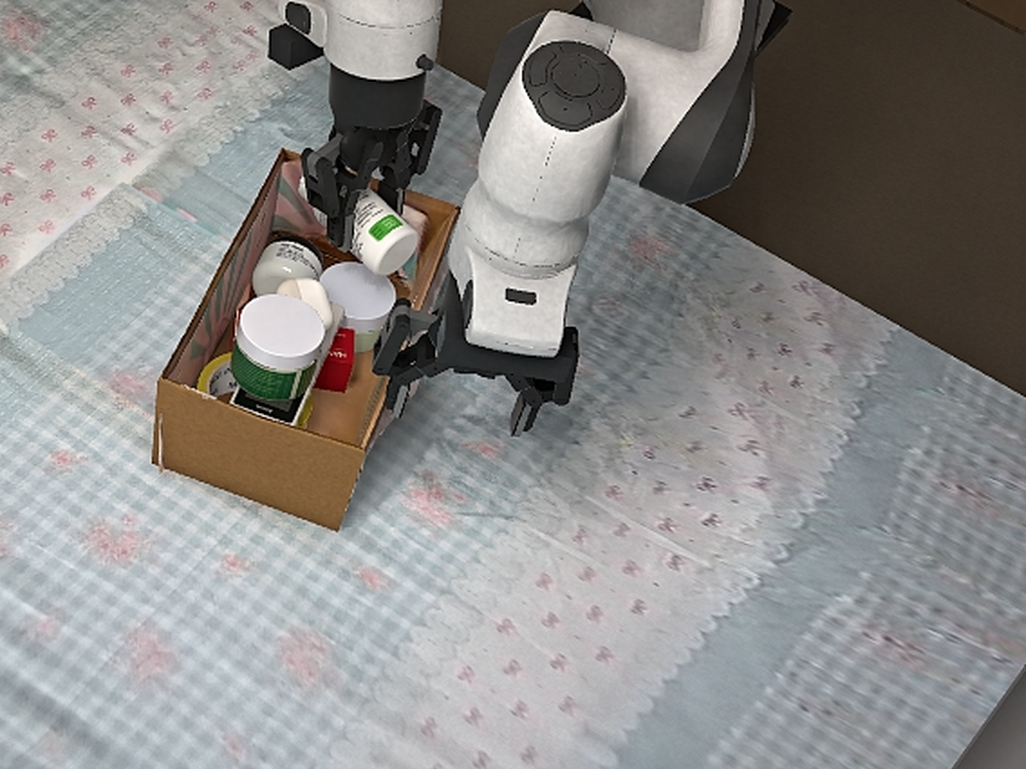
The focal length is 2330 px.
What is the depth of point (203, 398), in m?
1.773
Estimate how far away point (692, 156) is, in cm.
157.3
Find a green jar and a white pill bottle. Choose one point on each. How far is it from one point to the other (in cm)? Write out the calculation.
Green jar: at (280, 390), depth ≈ 181.9 cm
White pill bottle: at (392, 242), depth ≈ 187.3 cm
Gap across the image ≈ 14.9 cm
Depth gap = 187.3 − 181.9 = 5.4 cm
Distance = √(gap across the image² + depth gap²) = √(14.9² + 5.4²) = 15.8 cm
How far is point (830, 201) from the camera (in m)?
3.066
